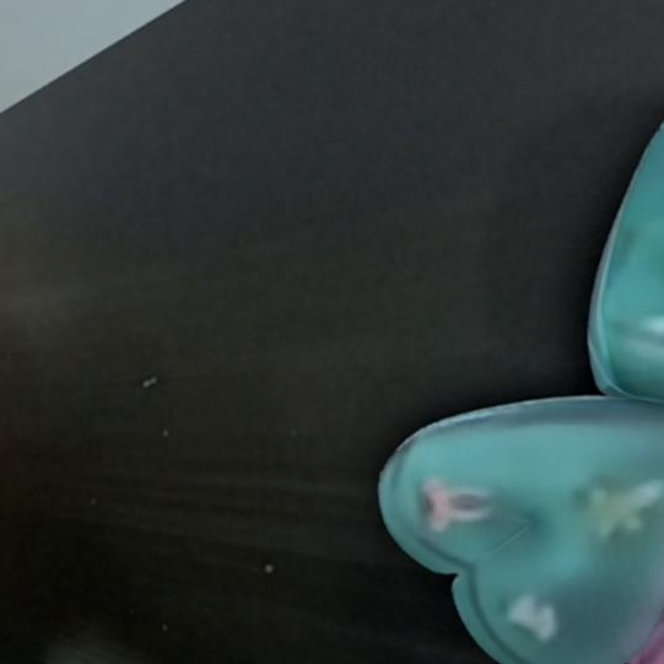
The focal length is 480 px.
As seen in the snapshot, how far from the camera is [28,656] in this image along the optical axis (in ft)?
0.453

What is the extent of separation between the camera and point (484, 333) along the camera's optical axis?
0.098 meters

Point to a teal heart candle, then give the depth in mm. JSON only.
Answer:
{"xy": [533, 581], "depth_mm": 70}

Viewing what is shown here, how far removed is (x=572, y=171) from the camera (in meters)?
0.097

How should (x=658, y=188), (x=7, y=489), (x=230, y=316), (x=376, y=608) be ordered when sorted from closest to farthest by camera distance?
(x=658, y=188), (x=376, y=608), (x=230, y=316), (x=7, y=489)

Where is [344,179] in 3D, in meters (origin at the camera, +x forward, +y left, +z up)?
(0.114, -0.001, 0.032)

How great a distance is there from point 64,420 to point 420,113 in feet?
0.426

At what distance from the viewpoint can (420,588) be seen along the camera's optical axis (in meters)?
0.095

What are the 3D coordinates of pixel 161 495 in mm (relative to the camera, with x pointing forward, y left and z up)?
(123, 48, -46)

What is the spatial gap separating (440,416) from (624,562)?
0.039 metres

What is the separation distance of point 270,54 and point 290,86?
0.011m

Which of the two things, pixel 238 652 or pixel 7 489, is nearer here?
pixel 238 652

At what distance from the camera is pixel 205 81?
5.24 inches

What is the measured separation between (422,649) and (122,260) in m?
0.126

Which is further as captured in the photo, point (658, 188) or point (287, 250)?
point (287, 250)

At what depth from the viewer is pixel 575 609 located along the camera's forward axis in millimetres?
67

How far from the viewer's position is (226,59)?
0.430 ft

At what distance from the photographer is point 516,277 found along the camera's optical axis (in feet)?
0.320
